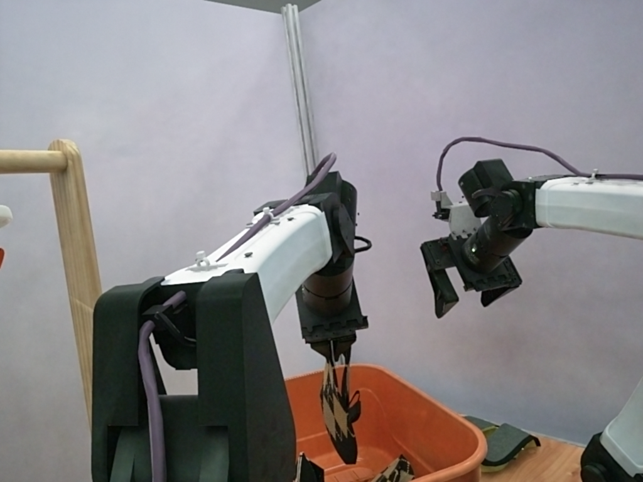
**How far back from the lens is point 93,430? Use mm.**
Roughly 270 millimeters.

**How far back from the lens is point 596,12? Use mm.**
Roughly 801 millimeters.

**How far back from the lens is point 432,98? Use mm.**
Roughly 1036 millimeters.

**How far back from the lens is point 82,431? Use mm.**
Roughly 920 millimeters.

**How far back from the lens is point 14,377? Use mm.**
Roughly 849 millimeters.

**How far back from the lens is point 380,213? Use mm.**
Roughly 1184 millimeters.

